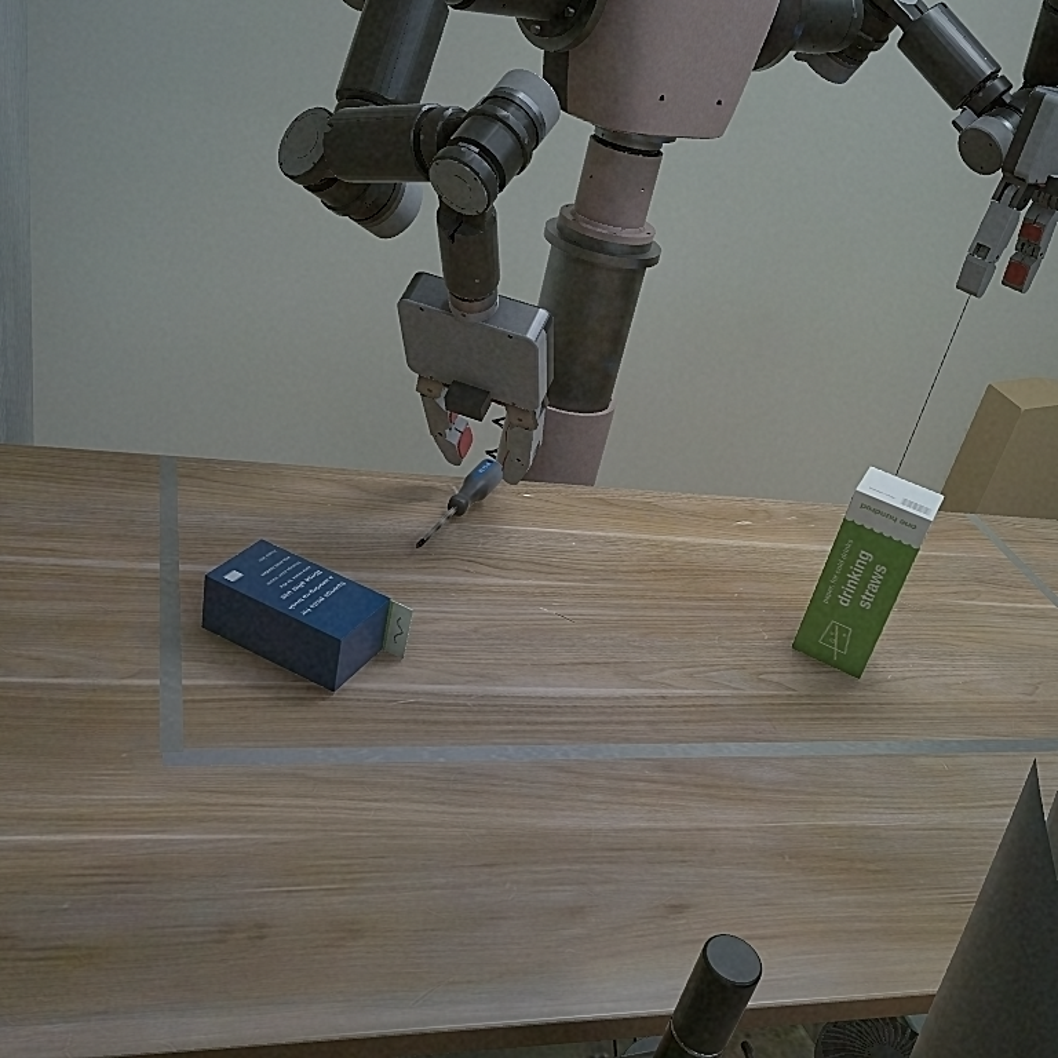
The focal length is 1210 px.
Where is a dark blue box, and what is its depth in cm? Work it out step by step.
Pixel: (338, 639)
Edges: (209, 573), (378, 652)
Apparent size = sqrt((378 - 209)^2 + (652 - 573)^2) = 187 px
Actual size ≈ 16.4 cm
Depth = focal length * actual size / apparent size = 1210 * 16.4 / 187 = 106.1 cm
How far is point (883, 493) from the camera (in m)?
1.15
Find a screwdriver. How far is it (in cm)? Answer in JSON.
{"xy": [484, 480], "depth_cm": 136.2}
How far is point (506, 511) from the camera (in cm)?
137.1
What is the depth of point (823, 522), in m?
1.52
